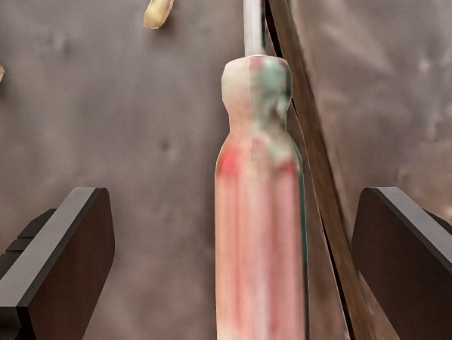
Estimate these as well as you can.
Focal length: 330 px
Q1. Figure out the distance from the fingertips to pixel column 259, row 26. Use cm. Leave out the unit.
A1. 5.0

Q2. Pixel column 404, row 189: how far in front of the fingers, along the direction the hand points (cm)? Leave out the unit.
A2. 1.9

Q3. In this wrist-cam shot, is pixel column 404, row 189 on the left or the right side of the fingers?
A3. right

